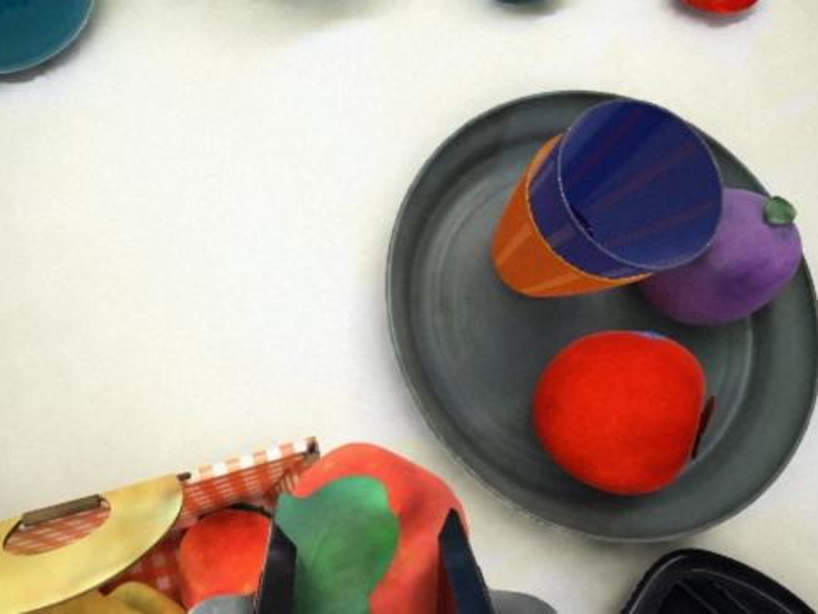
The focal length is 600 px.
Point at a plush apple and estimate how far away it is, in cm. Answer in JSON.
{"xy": [604, 401], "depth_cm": 27.1}
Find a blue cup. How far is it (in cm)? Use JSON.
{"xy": [610, 214], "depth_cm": 32.1}
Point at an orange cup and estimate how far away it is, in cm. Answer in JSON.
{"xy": [524, 239], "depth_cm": 28.7}
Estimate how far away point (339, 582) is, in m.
0.11
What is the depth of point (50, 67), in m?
0.35
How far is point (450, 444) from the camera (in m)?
0.30
